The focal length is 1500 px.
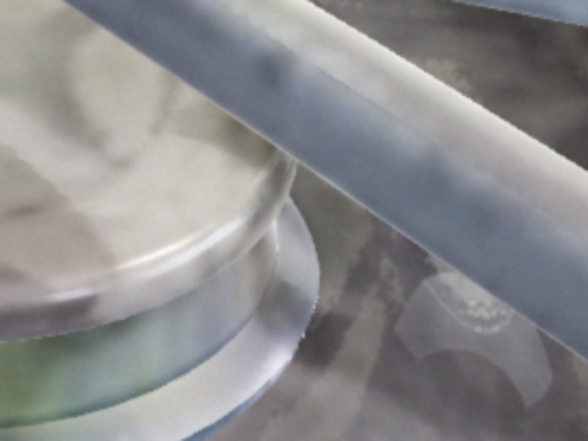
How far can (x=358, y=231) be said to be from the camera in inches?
7.69

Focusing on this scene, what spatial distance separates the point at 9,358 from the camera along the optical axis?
15.6cm

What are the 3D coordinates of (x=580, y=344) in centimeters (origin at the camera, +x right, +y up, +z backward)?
(2.2, -0.9, -11.3)

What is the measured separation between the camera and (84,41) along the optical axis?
18.0cm

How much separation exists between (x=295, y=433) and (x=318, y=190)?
4.2cm

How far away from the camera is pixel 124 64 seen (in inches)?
6.96

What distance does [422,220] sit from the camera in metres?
0.12

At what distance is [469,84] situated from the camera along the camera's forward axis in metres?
0.24

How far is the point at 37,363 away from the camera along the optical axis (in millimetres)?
157

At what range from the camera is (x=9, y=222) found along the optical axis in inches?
6.02

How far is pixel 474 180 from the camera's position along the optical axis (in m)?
0.12

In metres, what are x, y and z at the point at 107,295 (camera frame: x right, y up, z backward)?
(-0.018, -0.007, -0.152)

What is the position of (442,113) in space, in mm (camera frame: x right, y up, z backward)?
(12, 8, -118)
